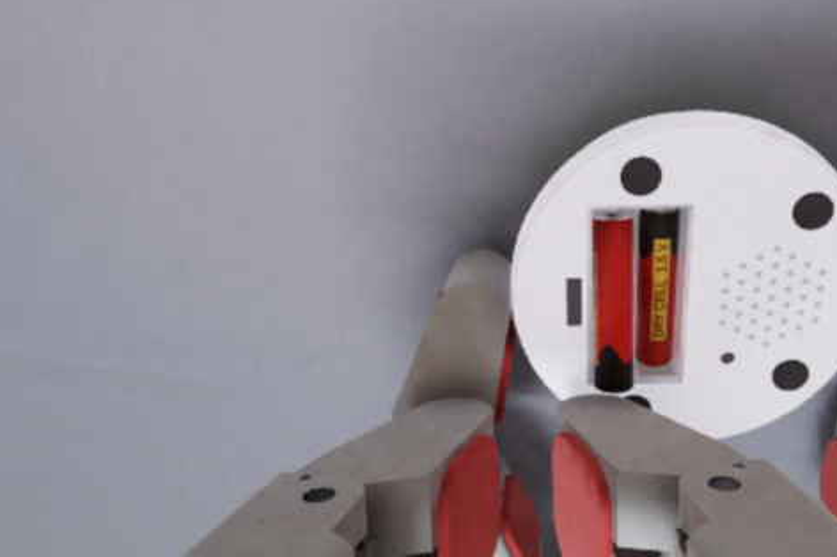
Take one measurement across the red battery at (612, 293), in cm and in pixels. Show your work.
Actual span ≈ 4.3 cm
Endpoints: (612, 220), (612, 393)
Span in pixels = 393 - 220 = 173 px
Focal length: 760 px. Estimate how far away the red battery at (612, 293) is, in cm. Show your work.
Depth = focal length * actual span / span in pixels = 760 * 4.3 / 173 = 18.9 cm
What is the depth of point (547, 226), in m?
0.17
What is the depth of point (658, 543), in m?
0.15
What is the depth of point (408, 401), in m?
0.20
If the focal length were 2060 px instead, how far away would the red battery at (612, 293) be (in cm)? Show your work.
Depth = focal length * actual span / span in pixels = 2060 * 4.3 / 173 = 51.2 cm
